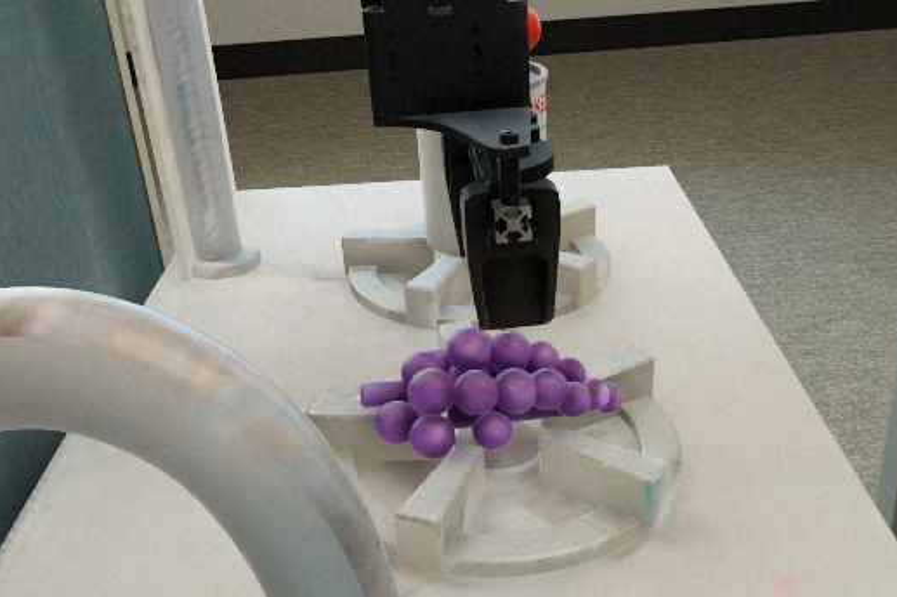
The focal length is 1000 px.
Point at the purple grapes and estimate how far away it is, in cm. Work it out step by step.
Position in the image: (479, 386)
Edges: (374, 421), (574, 359)
Span in pixels = √((574 - 374)² + (421 - 359)²) = 209 px
Real span ≈ 7.3 cm
Depth = focal length · real span / span in pixels = 1000 · 7.3 / 209 = 34.9 cm
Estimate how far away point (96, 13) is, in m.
0.536
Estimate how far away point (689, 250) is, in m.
0.519
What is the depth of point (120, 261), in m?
0.553
